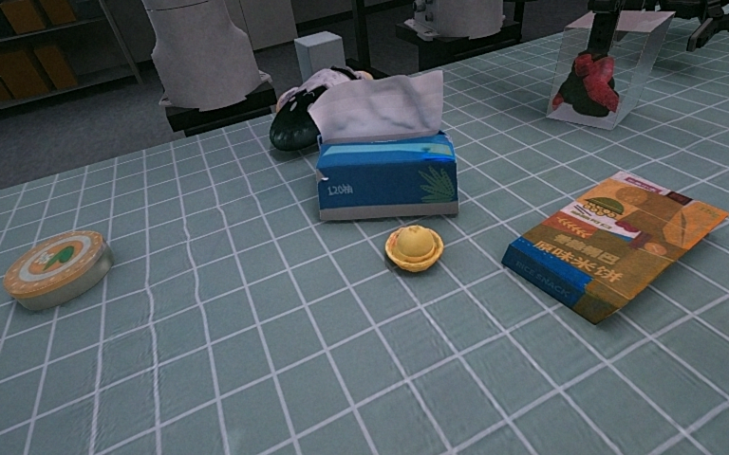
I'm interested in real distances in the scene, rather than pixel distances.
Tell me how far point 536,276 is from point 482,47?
61.0 cm

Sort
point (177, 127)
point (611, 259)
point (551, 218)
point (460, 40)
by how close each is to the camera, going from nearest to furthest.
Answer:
point (611, 259), point (551, 218), point (177, 127), point (460, 40)

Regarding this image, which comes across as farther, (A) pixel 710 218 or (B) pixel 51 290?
(B) pixel 51 290

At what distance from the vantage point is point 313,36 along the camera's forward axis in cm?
85.3

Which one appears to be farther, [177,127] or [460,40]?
[460,40]

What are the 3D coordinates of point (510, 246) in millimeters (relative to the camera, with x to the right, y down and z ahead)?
(113, 15, 306)

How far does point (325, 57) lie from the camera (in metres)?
0.829

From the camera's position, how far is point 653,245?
287mm

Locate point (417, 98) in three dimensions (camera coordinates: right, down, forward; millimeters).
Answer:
(45, -112, 340)

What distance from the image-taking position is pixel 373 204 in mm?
371

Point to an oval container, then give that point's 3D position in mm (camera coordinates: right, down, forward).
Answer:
(41,300), at (-274, 62, 334)

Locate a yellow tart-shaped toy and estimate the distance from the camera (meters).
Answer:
[416,249], 0.314 meters

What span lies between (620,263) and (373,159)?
205 mm

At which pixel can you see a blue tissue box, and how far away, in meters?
(353, 175), 0.356 meters

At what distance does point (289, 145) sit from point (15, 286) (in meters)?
0.290

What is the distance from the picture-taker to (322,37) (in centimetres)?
83.8

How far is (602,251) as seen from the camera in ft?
0.945

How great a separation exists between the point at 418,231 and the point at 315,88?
28.8 centimetres

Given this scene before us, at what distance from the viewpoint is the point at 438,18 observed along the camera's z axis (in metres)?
0.742

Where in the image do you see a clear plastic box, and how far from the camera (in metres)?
(633, 30), 0.399 metres

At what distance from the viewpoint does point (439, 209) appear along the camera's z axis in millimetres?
368
